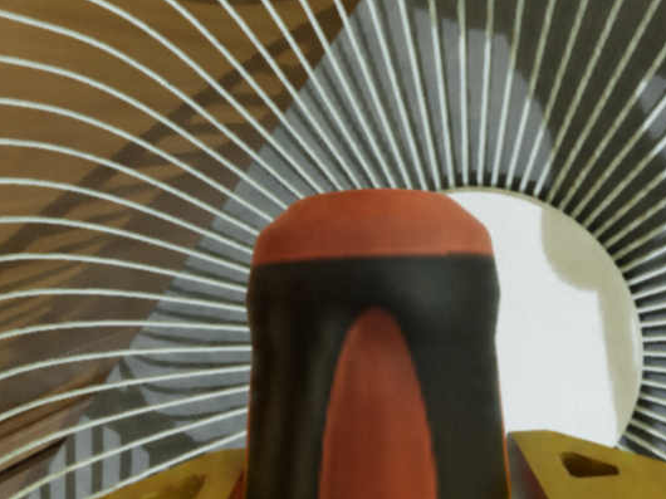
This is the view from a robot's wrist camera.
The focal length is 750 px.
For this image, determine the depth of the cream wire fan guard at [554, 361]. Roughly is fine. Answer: 0.16m.
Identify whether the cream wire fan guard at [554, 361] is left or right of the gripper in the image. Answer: Right.
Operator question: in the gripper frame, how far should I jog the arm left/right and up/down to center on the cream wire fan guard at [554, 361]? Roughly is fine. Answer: 0.04m to the right, 0.03m down.
